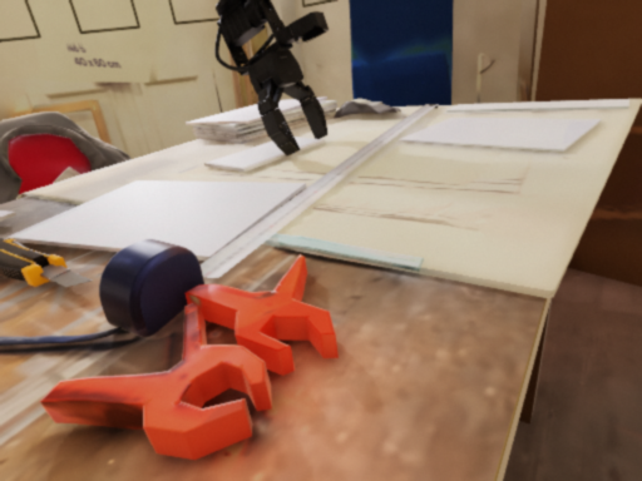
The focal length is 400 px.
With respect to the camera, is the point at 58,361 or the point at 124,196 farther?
the point at 124,196

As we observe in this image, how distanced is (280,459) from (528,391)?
0.941 m

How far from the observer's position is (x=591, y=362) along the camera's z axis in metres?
1.121

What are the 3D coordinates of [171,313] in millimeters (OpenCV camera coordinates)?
(-108, 53, 285)

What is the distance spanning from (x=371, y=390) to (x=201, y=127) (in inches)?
33.63

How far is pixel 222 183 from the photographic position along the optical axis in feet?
1.836

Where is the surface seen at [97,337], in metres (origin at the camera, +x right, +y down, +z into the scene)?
(-0.153, 0.067, 0.271)

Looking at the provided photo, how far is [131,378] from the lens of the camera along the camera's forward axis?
0.210m

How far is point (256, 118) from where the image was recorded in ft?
2.687

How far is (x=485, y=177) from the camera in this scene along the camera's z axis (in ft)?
1.552

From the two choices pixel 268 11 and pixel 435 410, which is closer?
pixel 435 410

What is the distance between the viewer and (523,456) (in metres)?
0.905

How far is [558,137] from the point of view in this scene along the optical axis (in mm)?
574

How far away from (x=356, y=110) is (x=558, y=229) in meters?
0.672

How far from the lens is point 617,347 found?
115.9cm

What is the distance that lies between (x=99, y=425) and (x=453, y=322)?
21.0 centimetres
